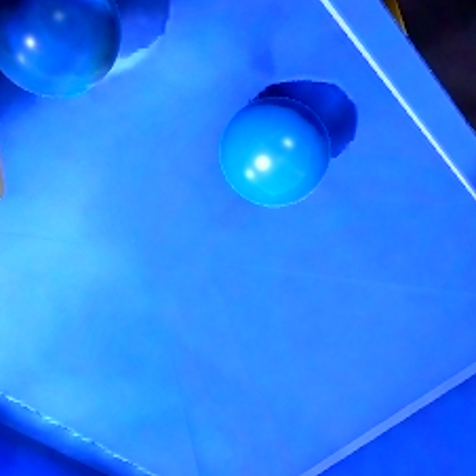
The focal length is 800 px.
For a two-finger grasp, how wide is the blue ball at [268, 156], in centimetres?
6 centimeters.
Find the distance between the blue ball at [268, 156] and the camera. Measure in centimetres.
43 centimeters.
